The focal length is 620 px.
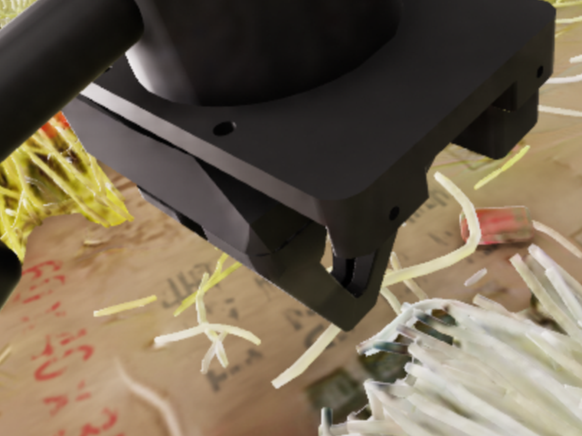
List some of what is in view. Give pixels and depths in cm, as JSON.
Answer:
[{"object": "stray chive stalk", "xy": [476, 233], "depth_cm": 20.9}]

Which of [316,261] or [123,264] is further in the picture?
[123,264]

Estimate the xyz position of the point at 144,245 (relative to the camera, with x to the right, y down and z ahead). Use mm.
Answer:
(-83, 16, 378)

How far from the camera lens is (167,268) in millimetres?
359

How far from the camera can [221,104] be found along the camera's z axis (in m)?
0.113

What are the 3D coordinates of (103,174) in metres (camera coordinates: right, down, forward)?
(-0.124, -0.029, 0.442)

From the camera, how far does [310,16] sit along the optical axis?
0.102 meters

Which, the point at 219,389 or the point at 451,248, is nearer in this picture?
the point at 219,389

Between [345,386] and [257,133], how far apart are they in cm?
19.5

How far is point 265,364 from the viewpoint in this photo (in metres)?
0.295

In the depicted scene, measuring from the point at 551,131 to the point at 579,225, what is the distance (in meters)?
0.090

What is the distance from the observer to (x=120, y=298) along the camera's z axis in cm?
34.8

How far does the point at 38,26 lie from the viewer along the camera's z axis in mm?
99

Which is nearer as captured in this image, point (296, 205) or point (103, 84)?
point (296, 205)

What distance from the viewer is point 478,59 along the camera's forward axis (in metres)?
0.105

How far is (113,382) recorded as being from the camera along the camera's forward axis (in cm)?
30.6

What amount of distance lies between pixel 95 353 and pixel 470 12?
26.3cm

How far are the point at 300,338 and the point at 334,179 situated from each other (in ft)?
0.719
